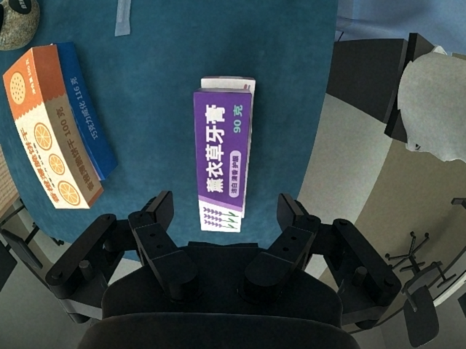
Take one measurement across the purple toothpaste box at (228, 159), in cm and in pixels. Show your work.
Real span ≈ 5.5 cm
Endpoints: (196, 159), (246, 159)
Span in the image = 246 - 196 = 50 px
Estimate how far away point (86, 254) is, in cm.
6.5
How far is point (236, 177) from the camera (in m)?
0.228
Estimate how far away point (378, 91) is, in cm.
25.1
